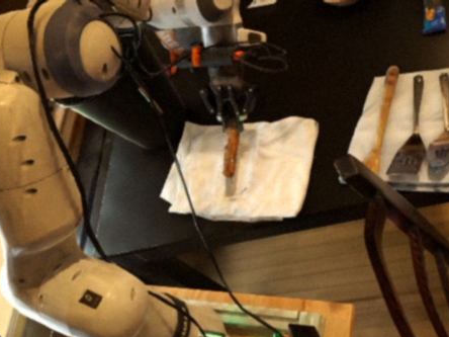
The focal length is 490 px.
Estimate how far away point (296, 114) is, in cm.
114.5
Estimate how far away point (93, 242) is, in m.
0.650
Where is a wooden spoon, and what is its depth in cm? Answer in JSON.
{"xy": [383, 115], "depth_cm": 100.9}
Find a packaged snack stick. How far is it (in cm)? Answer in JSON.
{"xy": [232, 156], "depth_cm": 105.1}
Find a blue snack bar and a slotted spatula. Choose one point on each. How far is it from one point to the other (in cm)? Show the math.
Blue snack bar: at (434, 12), depth: about 108.0 cm
Slotted spatula: at (410, 148), depth: about 95.7 cm
Gap in the image plane: about 32.6 cm
Depth gap = 108.0 - 95.7 = 12.3 cm
Straight-line distance = sqrt(gap in the image plane^2 + depth gap^2) = sqrt(32.6^2 + 12.3^2) = 34.8 cm
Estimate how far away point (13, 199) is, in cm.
56.8
